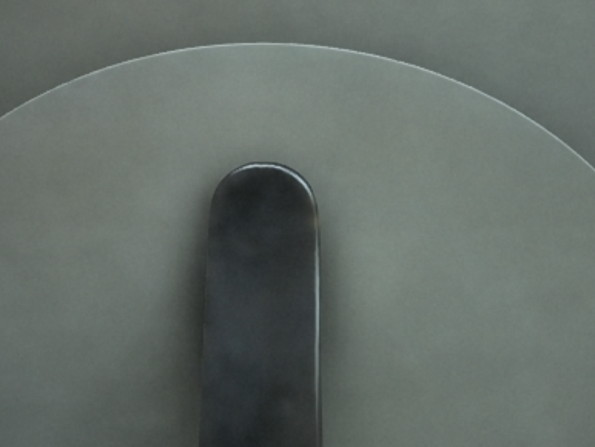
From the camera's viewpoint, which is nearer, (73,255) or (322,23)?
(73,255)

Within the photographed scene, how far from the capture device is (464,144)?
8.6 centimetres

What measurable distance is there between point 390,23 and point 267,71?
51 millimetres

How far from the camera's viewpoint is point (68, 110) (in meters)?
0.085

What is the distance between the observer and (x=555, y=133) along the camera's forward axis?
12.2cm

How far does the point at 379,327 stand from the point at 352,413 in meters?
0.022

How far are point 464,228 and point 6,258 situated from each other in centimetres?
9.3

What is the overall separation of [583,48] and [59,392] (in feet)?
0.496

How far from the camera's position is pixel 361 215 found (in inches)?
3.52

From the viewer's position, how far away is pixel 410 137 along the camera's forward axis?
86 millimetres

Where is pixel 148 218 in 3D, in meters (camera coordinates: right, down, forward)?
(-0.029, -0.001, 0.090)

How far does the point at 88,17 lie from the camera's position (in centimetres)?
12.1

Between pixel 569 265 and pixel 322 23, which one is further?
pixel 322 23

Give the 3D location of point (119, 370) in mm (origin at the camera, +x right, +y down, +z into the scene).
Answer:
(-39, 32, 98)

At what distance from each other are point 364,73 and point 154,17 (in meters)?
0.068

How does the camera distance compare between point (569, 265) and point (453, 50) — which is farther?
point (453, 50)

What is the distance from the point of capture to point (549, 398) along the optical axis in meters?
0.099

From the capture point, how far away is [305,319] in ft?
0.271

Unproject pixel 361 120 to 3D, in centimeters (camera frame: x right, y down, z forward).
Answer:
(1.2, -1.9, 8.5)

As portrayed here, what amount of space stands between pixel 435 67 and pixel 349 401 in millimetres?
87

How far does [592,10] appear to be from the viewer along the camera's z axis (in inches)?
4.49
